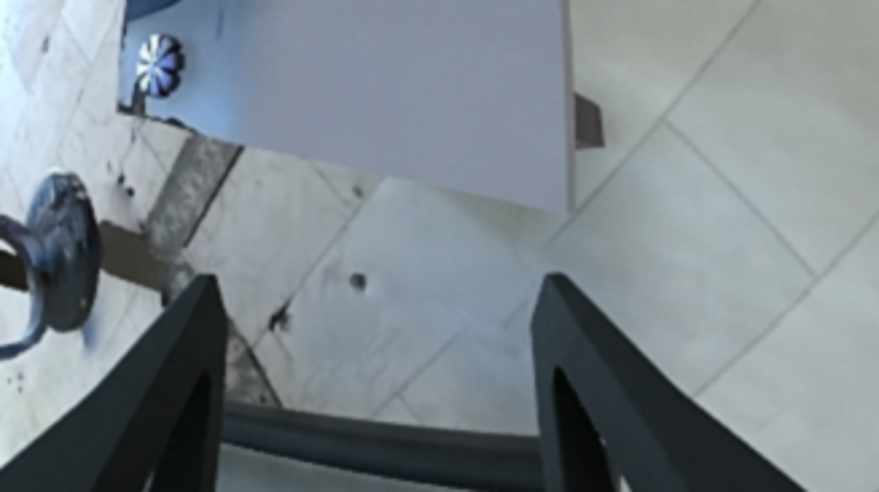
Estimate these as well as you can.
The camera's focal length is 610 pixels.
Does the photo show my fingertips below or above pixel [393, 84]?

The fingertips appear below pixel [393, 84] in the photo.

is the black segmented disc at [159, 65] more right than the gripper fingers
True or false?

false

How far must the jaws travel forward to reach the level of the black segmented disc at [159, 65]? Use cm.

The black segmented disc at [159, 65] is 20.5 centimeters ahead.

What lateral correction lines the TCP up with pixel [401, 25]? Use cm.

My estimate is 1.1 centimeters to the right.

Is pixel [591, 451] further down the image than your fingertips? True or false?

True.

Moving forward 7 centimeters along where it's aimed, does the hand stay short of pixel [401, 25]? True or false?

true

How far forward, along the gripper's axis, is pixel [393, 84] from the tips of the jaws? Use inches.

5.5 inches or so.

